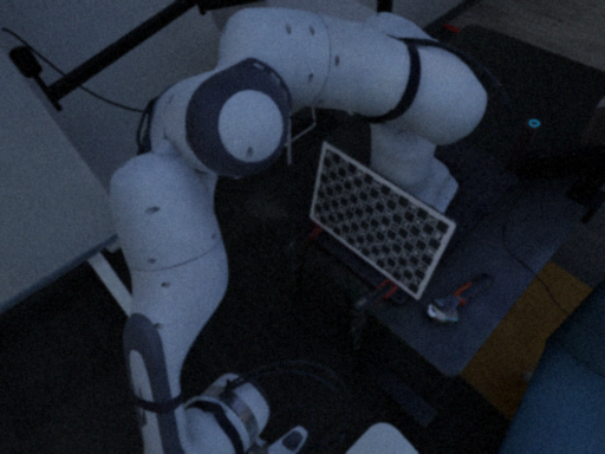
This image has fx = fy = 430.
* **the surface at column 572, row 421 z distance from camera:** 97.0 centimeters
* **the surface at column 135, row 396 camera range:** 47.9 centimeters
* **the checkerboard calibration board at column 416, row 250 distance to camera:** 77.2 centimeters
* **distant one of the surface at column 76, row 382, the surface at column 443, row 183:** the surface at column 76, row 382
